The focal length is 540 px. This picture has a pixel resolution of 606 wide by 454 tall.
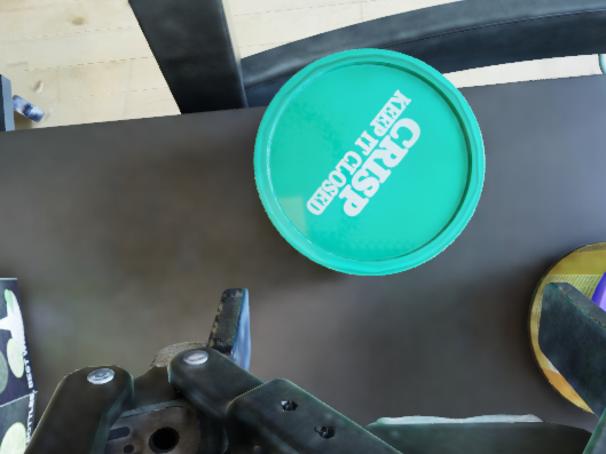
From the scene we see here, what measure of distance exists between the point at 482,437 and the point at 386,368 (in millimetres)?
173

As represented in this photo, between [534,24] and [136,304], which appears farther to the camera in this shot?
[534,24]

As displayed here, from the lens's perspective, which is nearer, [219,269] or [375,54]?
[375,54]

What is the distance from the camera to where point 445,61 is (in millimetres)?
330

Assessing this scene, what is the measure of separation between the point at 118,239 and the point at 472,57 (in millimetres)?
233

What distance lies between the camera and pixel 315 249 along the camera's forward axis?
0.663ft

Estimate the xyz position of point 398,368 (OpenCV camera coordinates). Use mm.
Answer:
(46, 68, 262)

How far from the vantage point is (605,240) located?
0.267m

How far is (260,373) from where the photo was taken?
262mm

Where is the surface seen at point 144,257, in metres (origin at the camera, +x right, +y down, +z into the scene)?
(-0.078, 0.015, 0.267)

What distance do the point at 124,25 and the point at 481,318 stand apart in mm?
992

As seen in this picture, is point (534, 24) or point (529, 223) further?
point (534, 24)

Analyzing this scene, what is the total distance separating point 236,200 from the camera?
269mm

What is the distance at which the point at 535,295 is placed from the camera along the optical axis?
10.30 inches

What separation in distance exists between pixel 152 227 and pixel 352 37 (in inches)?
5.90

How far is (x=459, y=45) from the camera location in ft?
1.036

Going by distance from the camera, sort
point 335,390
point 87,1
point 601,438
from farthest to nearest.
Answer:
point 87,1, point 335,390, point 601,438

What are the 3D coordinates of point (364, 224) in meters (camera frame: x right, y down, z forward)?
(0.023, -0.001, 0.205)

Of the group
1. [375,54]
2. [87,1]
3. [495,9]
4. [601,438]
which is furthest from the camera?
[87,1]

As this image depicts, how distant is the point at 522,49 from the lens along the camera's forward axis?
1.093 feet

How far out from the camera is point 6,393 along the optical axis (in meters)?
0.234

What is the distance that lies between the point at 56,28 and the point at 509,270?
104.9 centimetres

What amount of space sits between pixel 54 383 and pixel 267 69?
0.640ft
